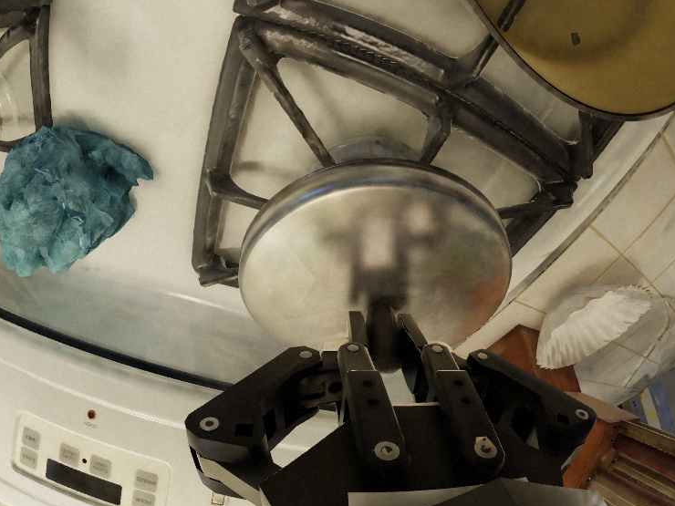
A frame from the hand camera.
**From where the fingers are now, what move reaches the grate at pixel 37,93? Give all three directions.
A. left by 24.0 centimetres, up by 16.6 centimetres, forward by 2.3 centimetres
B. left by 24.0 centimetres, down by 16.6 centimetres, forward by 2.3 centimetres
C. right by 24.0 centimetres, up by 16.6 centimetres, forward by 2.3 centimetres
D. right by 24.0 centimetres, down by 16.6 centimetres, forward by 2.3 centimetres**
A

